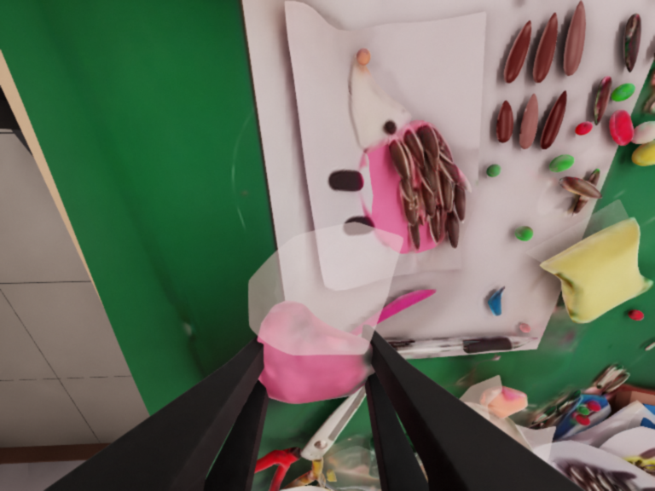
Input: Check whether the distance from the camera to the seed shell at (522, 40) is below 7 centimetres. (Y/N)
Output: N.
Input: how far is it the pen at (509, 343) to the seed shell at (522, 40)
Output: Approximately 19.9 centimetres.
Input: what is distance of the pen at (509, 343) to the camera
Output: Approximately 18.2 centimetres.
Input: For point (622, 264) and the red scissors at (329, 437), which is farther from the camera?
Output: The red scissors at (329, 437).
